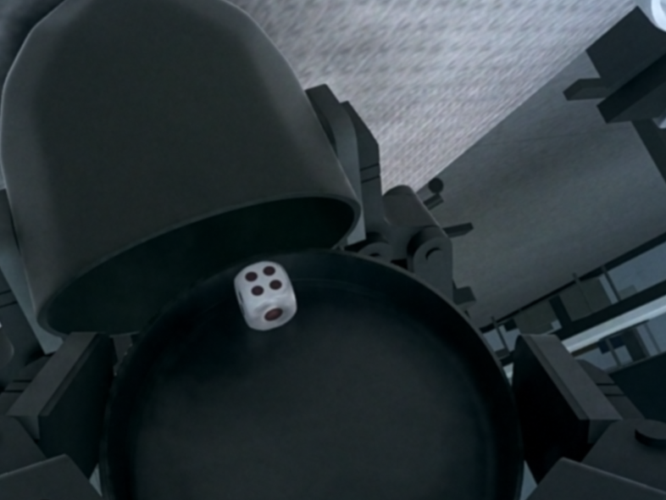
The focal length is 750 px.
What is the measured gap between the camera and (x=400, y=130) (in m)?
0.313

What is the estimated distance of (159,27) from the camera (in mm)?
149

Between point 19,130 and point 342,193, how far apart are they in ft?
0.225

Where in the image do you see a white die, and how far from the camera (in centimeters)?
[258, 291], 16.0 centimeters

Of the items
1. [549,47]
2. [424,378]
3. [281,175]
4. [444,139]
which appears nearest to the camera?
[281,175]

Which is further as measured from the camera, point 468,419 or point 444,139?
point 444,139

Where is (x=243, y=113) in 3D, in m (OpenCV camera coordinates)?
(-0.018, -0.027, 0.147)

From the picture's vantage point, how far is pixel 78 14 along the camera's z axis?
5.98 inches

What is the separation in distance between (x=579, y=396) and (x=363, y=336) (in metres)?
0.057

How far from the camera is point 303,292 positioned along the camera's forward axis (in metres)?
0.175

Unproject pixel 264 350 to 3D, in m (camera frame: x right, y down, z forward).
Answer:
(-0.015, 0.022, 0.166)

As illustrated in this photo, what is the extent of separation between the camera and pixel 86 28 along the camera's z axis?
14.9cm

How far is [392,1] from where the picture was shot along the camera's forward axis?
0.220 m

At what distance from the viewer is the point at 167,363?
0.535ft

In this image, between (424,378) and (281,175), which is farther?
(424,378)

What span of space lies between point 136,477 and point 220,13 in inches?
3.87

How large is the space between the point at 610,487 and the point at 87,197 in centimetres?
10.0

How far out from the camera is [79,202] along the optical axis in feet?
0.456
